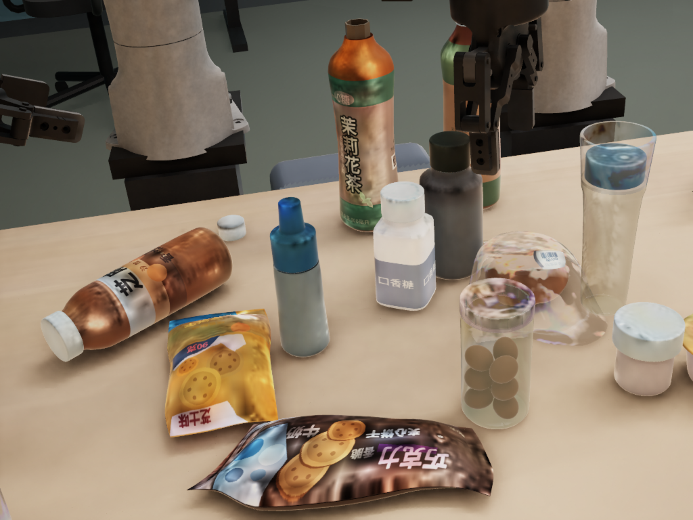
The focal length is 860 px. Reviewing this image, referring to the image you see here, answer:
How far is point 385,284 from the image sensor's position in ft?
2.562

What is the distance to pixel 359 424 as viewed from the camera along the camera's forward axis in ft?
2.037

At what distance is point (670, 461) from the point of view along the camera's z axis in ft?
1.992

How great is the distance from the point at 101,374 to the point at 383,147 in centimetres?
35.2

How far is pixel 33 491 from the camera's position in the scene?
62.9 centimetres

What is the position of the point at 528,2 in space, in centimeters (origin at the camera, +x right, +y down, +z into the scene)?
(13.4, -18.9, 63.1)

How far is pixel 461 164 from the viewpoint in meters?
0.775

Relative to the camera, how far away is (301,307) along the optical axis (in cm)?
71.3

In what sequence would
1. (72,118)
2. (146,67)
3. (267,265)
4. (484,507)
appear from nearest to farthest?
(484,507), (72,118), (267,265), (146,67)

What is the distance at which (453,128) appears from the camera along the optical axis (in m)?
0.897

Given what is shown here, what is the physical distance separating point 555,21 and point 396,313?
49.1 centimetres

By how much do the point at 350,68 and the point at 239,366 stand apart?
0.314 m

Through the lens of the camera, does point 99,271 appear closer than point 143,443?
No

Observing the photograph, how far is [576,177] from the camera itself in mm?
995

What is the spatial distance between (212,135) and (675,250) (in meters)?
0.570

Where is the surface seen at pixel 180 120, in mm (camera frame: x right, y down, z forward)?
(-205, -172, 1062)

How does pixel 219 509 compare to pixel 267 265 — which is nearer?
pixel 219 509
